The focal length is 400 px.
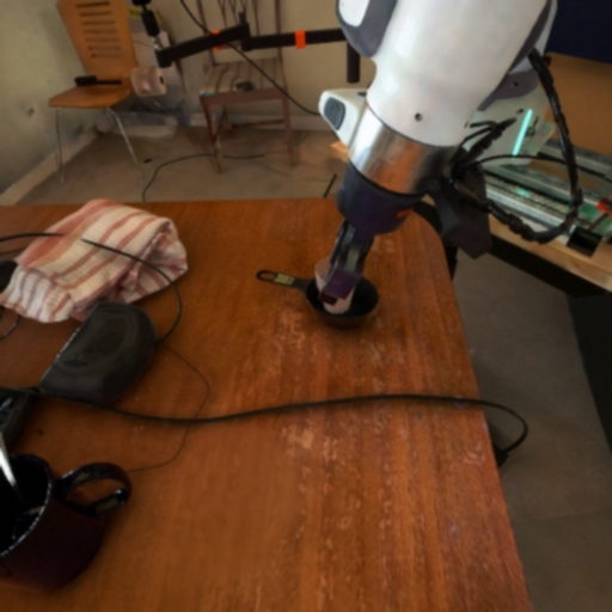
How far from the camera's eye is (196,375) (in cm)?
48.6

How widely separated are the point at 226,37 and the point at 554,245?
0.820m

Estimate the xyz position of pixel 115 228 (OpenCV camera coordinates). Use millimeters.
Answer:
(-268, -109, 565)

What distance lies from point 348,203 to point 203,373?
26.7 cm

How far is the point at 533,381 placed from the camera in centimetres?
133.2

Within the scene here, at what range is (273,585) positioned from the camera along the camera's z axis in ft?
1.102

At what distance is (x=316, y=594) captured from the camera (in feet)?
1.080

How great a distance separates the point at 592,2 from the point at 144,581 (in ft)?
4.648

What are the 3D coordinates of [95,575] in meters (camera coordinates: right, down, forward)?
(-0.184, 0.235, 0.350)

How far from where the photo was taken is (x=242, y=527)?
1.206ft

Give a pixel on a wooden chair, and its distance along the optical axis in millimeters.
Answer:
[237, 89], 2094 millimeters

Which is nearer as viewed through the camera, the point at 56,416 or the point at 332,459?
the point at 332,459

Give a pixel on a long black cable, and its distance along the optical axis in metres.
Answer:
(269, 410), 0.440 metres

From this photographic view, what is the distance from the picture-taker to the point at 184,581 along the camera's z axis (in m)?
0.342

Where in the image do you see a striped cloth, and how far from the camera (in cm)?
(69,268), 53.7 cm

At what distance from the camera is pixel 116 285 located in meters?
0.562

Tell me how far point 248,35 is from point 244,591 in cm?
106.8

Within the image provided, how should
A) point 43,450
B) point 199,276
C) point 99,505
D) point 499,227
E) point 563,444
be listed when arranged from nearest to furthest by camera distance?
point 99,505
point 43,450
point 199,276
point 499,227
point 563,444

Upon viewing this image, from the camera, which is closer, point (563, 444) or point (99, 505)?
point (99, 505)

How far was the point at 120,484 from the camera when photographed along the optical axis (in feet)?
1.320
